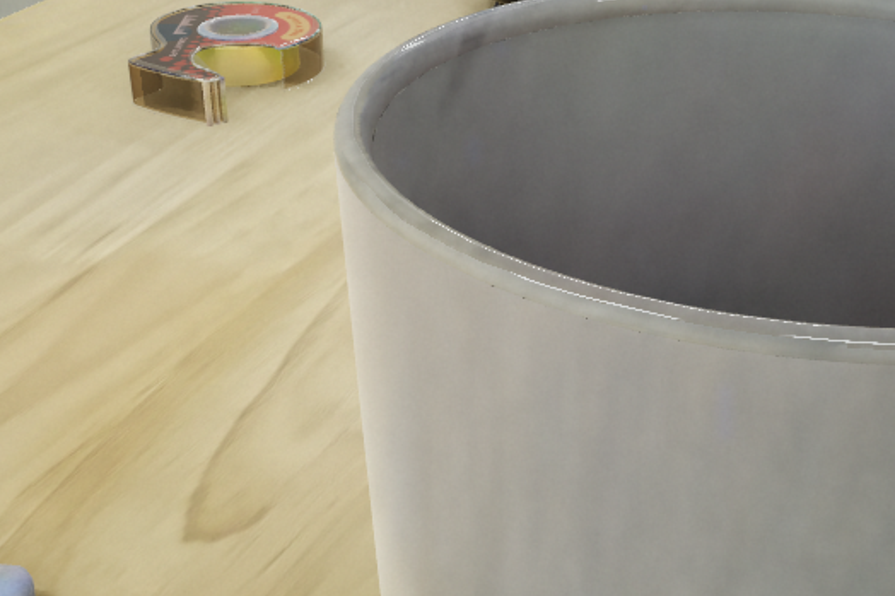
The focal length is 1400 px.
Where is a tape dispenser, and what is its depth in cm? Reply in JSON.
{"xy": [181, 53], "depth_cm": 48.9}
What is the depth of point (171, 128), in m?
0.470
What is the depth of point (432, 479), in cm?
11.7
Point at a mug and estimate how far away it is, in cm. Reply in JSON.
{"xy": [873, 473], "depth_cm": 9.5}
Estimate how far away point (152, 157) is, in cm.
44.9
